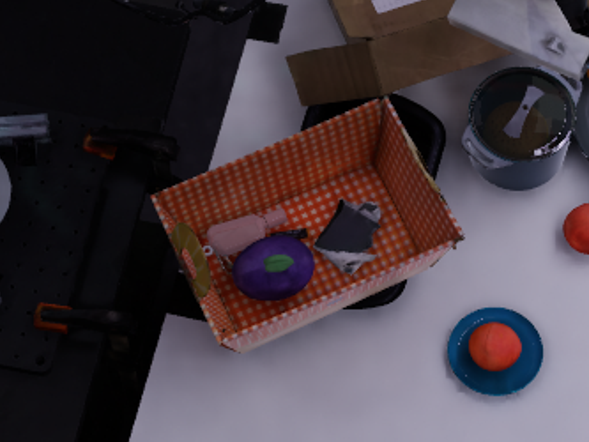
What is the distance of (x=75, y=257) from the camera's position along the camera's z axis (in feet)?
7.29

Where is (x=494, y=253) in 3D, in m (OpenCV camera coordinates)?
(0.213, 0.035, 2.177)

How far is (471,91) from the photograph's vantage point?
2262 mm

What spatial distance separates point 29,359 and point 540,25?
67.8 cm

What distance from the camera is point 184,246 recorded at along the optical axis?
2.04 metres

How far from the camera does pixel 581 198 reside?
220.2 cm

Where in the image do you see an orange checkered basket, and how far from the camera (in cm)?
(391, 172), 213.9 cm

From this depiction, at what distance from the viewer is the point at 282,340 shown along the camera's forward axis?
7.027 ft

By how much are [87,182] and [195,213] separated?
19.1cm

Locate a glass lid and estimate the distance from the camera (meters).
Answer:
(543,122), 2.142 meters

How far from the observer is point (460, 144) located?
2.23 m

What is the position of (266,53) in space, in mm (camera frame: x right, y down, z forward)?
(-31, -185, 2289)

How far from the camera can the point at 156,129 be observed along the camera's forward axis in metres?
2.30

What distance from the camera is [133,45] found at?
2.35 metres
